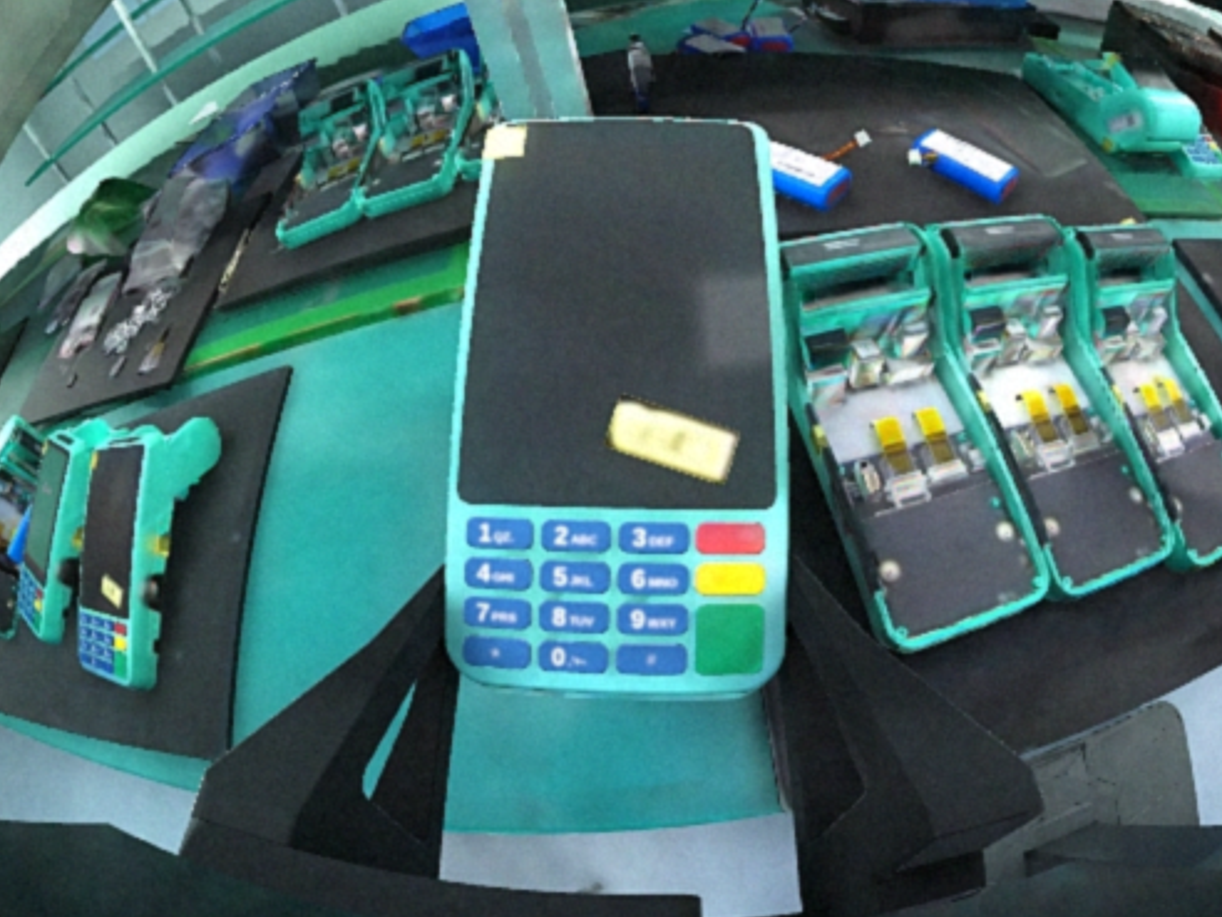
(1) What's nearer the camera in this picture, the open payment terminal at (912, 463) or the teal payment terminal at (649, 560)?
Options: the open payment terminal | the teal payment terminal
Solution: the teal payment terminal
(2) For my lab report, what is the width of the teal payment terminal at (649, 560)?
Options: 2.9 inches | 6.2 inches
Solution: 2.9 inches
